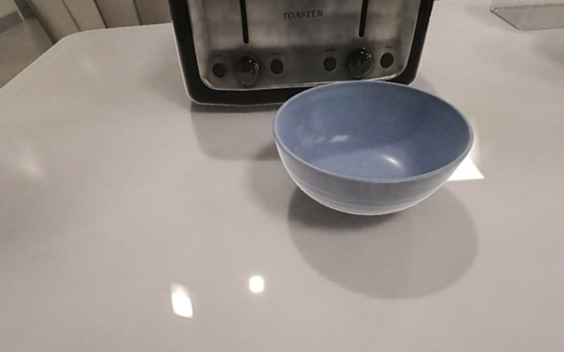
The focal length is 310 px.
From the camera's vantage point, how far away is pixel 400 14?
12.61 inches

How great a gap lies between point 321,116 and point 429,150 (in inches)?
3.63

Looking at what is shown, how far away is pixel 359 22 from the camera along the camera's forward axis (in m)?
0.321

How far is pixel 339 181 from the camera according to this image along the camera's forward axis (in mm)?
177

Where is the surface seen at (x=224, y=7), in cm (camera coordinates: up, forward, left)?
(15.3, 30.6, 5.2)

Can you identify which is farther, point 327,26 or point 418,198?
point 327,26

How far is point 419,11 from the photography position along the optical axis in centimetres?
31.4

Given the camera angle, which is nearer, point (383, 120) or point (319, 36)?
point (383, 120)

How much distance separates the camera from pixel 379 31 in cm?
32.6

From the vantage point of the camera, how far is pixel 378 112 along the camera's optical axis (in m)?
0.279

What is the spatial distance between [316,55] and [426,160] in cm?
15.8

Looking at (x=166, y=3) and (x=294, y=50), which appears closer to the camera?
(x=294, y=50)

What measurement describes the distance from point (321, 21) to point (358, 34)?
0.040m

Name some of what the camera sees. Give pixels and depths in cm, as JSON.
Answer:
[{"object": "blue bowl", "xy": [415, 151], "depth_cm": 25.9}]

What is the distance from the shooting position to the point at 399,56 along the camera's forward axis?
1.112ft

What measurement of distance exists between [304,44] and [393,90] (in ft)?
0.354

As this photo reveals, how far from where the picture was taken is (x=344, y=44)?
0.330 m

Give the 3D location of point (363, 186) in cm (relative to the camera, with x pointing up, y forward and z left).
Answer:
(-0.6, 17.4, -4.6)
